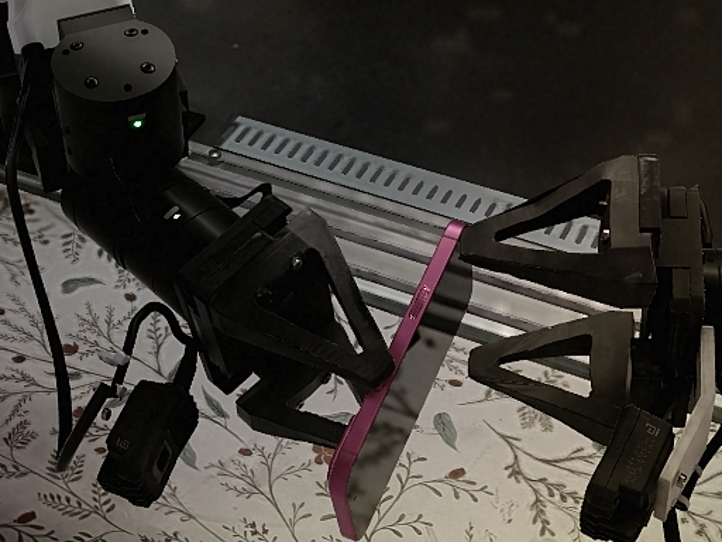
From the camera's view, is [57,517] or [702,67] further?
[702,67]

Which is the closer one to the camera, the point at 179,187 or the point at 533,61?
the point at 179,187

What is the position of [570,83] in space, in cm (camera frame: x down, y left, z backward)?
(-14.4, -16.1, -112.2)

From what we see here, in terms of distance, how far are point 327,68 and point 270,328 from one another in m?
0.541

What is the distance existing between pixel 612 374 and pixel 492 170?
1.257ft

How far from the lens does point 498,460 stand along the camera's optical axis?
0.859 m

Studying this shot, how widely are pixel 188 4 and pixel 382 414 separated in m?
0.661

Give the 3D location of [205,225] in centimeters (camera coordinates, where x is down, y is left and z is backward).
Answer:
(-2.2, 7.5, -69.8)

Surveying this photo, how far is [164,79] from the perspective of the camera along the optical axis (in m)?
0.660

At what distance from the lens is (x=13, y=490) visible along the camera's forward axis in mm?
853

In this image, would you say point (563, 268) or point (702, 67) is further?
point (702, 67)

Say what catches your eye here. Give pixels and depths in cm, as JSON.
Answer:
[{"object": "magenta phone", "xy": [364, 480], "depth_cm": 64.2}]

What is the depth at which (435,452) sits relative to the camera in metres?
0.865

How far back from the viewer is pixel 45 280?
98.0cm

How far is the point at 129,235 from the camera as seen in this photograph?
70.9 centimetres

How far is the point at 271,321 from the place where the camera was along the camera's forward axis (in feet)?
2.090

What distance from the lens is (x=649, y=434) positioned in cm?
59.5

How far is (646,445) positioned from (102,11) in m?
0.321
